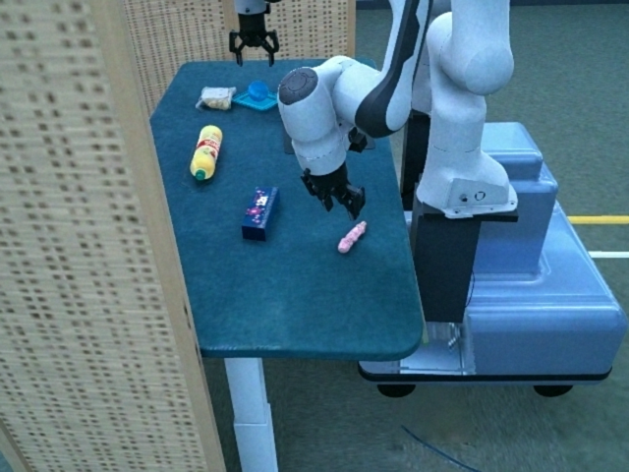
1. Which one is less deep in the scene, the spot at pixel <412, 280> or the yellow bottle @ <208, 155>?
the spot at pixel <412, 280>
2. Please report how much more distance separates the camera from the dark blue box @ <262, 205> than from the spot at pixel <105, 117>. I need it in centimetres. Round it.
55 centimeters
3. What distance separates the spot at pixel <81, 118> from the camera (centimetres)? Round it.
70 centimeters
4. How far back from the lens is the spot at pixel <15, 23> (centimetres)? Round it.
63 centimeters
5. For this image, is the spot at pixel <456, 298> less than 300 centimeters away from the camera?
yes
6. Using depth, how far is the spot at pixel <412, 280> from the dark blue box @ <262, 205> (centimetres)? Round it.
37 centimeters
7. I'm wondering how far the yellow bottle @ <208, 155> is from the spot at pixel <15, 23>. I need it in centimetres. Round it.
76 centimeters
